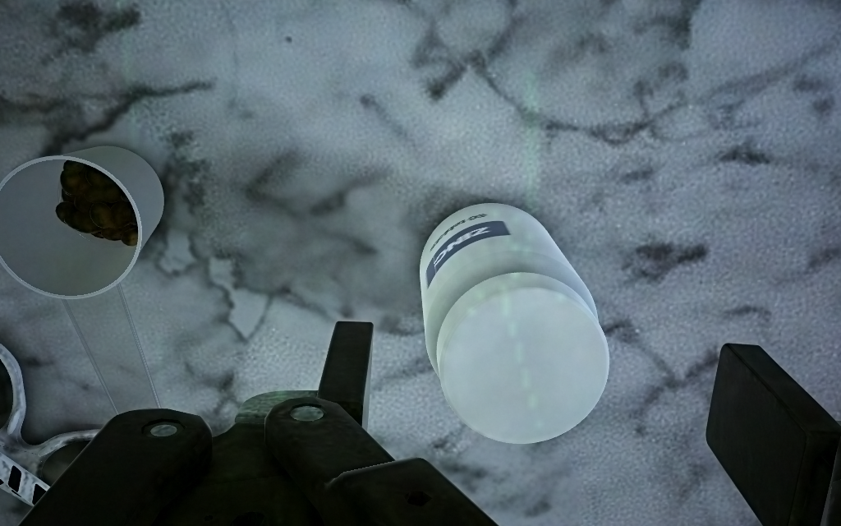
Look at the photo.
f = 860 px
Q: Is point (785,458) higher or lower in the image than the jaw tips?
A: Lower.
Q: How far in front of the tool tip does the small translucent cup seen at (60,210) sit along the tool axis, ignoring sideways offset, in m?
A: About 0.140 m.
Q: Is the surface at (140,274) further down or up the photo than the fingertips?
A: Up.
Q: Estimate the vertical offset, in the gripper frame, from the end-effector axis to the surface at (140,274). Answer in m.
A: Down 0.028 m.
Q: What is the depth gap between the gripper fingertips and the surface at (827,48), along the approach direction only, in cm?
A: About 15.5 cm.
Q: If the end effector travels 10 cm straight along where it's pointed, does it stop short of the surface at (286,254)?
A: Yes.
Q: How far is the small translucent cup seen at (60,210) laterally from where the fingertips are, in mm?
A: Left 149 mm.
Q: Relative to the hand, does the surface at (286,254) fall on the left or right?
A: Left.
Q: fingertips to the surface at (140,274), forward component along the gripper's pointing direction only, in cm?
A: About 15.0 cm.
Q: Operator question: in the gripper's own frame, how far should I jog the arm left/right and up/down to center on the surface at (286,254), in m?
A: Left 0.071 m / down 0.021 m.
